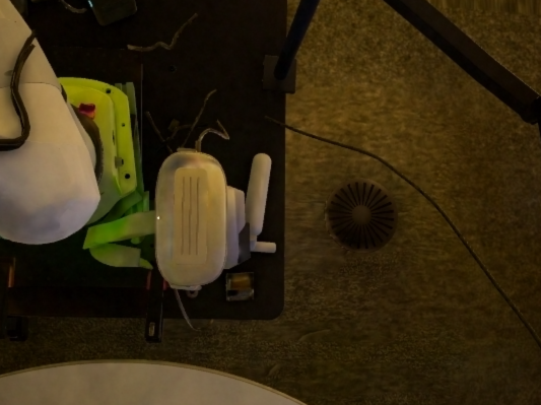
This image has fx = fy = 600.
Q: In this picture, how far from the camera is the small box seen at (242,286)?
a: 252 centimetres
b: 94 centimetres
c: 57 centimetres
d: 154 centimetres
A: b
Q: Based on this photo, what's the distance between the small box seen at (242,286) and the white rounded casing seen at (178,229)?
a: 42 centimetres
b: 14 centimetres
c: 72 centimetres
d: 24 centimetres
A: d
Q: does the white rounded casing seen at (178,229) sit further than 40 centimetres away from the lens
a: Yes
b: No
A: a
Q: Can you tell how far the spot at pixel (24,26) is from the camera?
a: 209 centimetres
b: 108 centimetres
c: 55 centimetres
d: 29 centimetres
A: c
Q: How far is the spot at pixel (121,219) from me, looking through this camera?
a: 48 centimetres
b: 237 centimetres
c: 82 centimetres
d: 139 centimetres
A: c
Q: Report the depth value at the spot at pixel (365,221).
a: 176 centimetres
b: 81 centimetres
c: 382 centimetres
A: a
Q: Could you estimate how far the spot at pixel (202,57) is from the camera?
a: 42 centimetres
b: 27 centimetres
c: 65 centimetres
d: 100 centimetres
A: d
